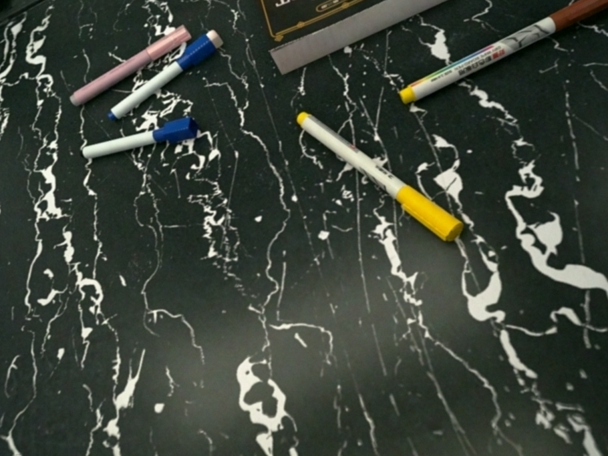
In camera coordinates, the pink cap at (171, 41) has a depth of 18 in.
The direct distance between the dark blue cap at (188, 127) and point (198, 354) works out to 7 in.
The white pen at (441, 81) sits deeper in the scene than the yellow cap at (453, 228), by 2 in.
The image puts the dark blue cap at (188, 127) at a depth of 16 in.
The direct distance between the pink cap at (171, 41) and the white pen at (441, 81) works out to 10 in.
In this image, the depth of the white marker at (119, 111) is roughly 18 in.
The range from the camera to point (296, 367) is 11 in.
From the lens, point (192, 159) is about 16 in away.
